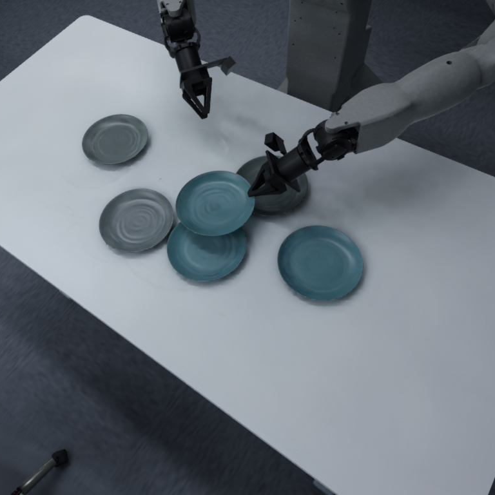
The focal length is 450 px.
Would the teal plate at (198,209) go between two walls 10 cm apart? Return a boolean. False
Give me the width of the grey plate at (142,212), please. The real width of the grey plate at (142,212) is roughly 18.4 cm.
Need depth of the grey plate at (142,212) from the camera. The camera is separated from the grey plate at (142,212) by 110.3 cm.
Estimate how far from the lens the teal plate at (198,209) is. The camera sees the teal plate at (198,209) at a depth of 104.0 cm.
